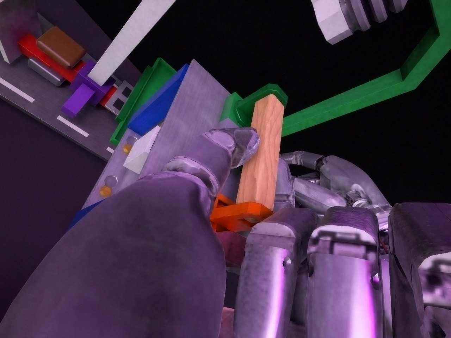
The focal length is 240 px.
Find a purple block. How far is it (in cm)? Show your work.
Pixel: (72, 107)
Opposite edges: (66, 114), (88, 87)
Apparent span = √((88 − 66)² + (114 − 87)²) = 35 px
True span ≈ 3.8 cm
Distance = focal length × true span / apparent span = 240 × 3.8 / 35 = 26.1 cm
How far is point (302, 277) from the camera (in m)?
0.089
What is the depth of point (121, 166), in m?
0.209
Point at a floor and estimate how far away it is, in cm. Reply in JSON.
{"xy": [108, 185], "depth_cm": 20.0}
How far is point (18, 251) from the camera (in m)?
0.233
